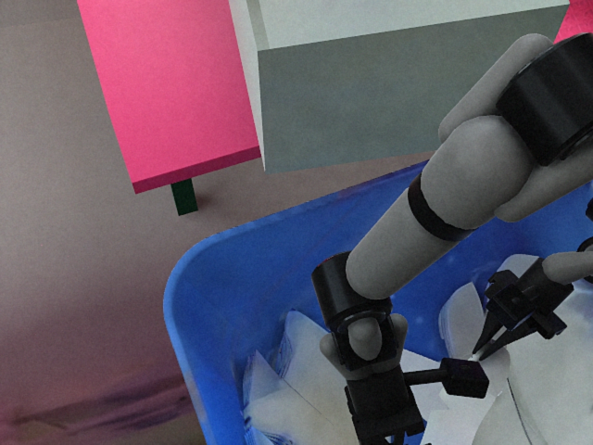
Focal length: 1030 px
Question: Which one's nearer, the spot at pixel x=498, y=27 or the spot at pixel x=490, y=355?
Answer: the spot at pixel x=498, y=27

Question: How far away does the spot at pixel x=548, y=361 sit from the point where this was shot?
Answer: 1.39 m

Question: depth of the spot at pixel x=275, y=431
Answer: 1.36 m

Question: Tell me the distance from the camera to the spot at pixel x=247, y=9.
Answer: 1.00 m

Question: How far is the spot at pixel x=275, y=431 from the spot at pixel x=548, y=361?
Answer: 0.38 m

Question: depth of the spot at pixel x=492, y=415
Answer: 1.40 m

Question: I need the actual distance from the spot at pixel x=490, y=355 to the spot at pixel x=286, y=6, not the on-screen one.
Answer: 0.55 m

